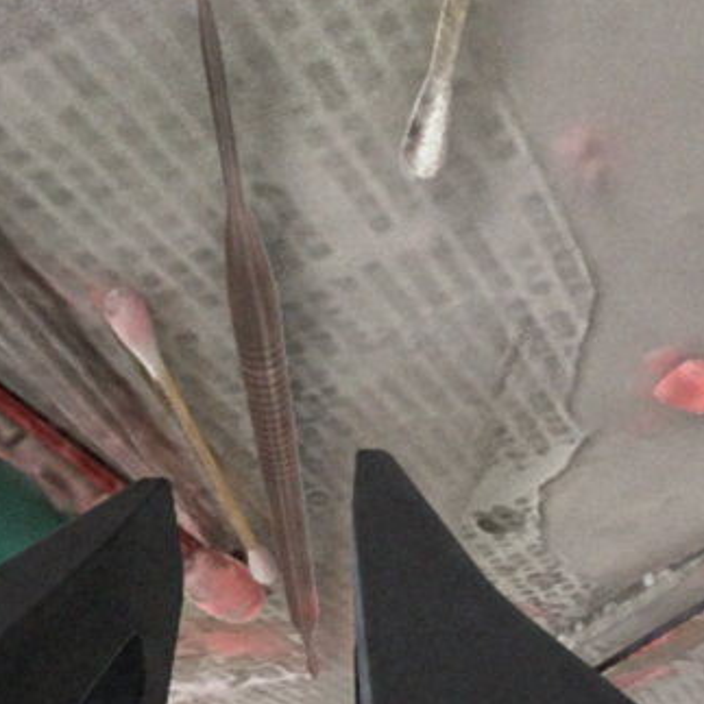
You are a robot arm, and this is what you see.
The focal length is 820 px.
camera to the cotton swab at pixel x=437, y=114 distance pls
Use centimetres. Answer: It's roughly 8.0cm from the lens.
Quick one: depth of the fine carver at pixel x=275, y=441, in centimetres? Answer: Maybe 11.7cm.
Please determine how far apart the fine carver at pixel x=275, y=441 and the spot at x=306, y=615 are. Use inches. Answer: Roughly 2.3in.
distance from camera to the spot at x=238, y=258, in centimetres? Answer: Approximately 9.3cm.
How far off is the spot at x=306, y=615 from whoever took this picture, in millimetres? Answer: Maybe 160mm.
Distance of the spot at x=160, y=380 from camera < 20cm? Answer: yes
